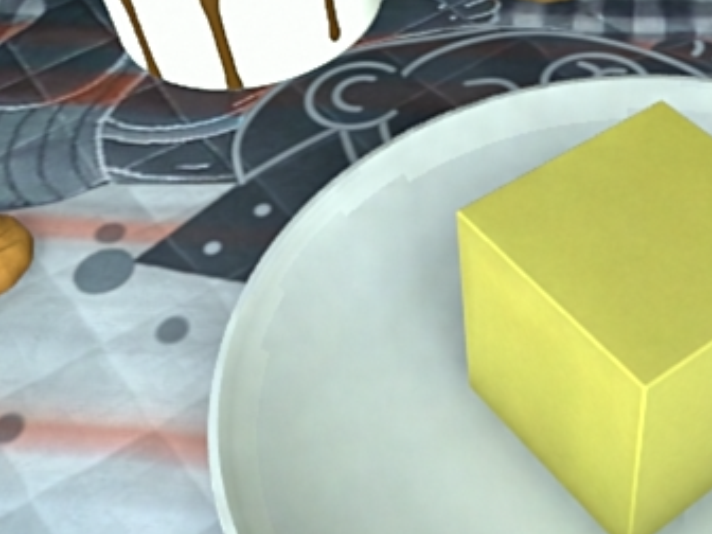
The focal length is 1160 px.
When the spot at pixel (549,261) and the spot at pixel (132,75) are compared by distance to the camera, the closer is the spot at pixel (549,261).
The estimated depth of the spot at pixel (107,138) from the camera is 38.2 centimetres.
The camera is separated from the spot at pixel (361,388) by 28.8 centimetres.
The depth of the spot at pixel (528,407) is 25.7 centimetres.
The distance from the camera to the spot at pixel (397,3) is 41.0 centimetres.
